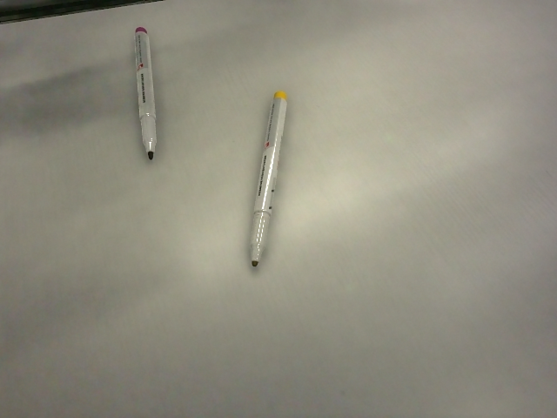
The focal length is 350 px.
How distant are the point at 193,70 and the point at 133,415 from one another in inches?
9.05

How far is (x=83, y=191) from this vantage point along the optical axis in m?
0.210

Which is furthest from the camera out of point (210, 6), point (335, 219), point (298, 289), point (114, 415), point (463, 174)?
point (210, 6)

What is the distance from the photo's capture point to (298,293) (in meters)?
0.184

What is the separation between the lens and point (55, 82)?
0.258m

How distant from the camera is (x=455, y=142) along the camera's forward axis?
0.807ft

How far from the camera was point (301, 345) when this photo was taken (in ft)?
0.559

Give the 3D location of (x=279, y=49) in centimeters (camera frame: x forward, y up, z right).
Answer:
(29.2, 13.2, 0.1)

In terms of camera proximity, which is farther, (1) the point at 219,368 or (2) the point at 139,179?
(2) the point at 139,179

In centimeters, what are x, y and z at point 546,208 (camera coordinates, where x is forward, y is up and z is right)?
(22.0, 0.0, 16.7)

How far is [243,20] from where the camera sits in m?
0.311

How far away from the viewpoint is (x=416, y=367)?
168 millimetres

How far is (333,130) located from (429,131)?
6.9cm

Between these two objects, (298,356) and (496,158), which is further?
(496,158)

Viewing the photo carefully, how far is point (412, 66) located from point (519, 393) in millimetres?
237

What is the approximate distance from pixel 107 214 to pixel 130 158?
1.63 inches

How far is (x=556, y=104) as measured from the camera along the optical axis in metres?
0.272

